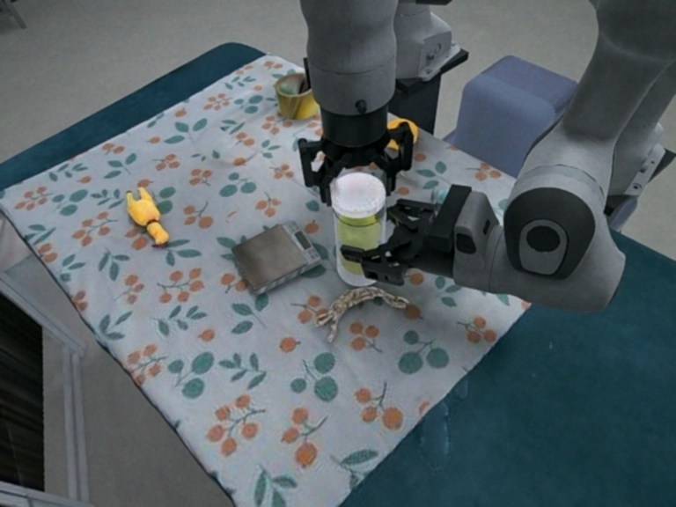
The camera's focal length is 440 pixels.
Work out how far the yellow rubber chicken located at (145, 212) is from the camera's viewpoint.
80.2 centimeters.
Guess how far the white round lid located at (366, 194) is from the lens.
59.5 centimeters.
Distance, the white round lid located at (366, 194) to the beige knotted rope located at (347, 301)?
18.5 centimeters.
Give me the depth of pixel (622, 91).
44.0 centimeters.
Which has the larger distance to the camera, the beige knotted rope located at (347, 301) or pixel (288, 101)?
Pixel (288, 101).
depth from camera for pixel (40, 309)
128.8 centimeters.
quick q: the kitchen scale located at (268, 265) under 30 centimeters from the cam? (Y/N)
N.
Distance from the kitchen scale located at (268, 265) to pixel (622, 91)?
52.5 centimeters.
